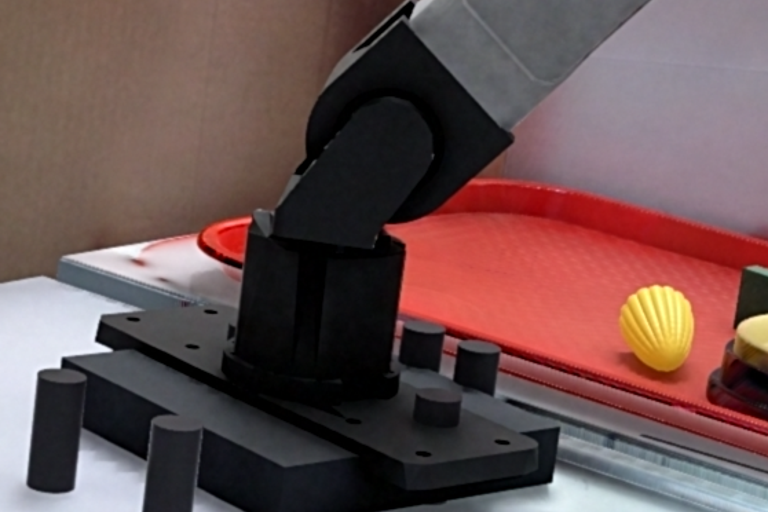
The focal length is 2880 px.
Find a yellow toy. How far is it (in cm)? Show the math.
Pixel: (666, 326)
Opposite edges: (633, 352), (685, 300)
Span in pixels = √((685 - 633)² + (352 - 300)²) = 74 px
Real span ≈ 3.3 cm
Depth = focal length · real span / span in pixels = 2880 · 3.3 / 74 = 128.4 cm
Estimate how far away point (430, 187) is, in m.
1.080
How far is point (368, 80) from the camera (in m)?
1.071
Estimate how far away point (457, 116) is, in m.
1.073
